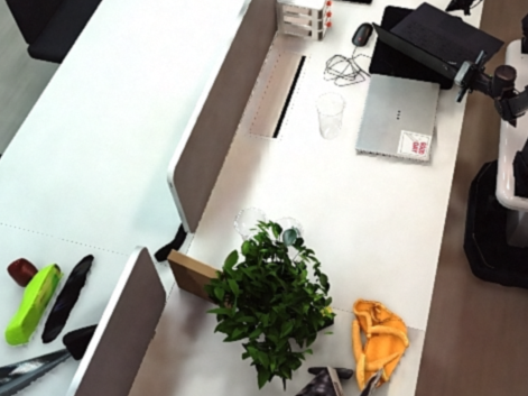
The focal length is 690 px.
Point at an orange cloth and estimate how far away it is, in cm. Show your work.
Pixel: (370, 316)
Endpoints: (374, 300), (385, 381)
Size in the image = √((385 - 374)² + (381 - 300)²) = 82 px
Actual size ≈ 21.6 cm
Distance from the camera = focal length × actual size / size in the image = 690 × 21.6 / 82 = 181.8 cm
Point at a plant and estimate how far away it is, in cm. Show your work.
Pixel: (252, 285)
Endpoints: (224, 265), (314, 340)
Size in the image = √((314 - 224)² + (340 - 265)²) = 117 px
Actual size ≈ 28.8 cm
Distance from the camera = focal length × actual size / size in the image = 690 × 28.8 / 117 = 169.8 cm
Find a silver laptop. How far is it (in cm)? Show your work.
Pixel: (406, 127)
Endpoints: (363, 111), (434, 123)
Size in the image = √((434 - 363)² + (123 - 111)²) = 72 px
Actual size ≈ 23.2 cm
Distance from the camera = focal length × actual size / size in the image = 690 × 23.2 / 72 = 222.3 cm
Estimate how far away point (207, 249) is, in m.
2.001
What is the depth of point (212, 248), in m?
2.003
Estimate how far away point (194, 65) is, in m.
2.438
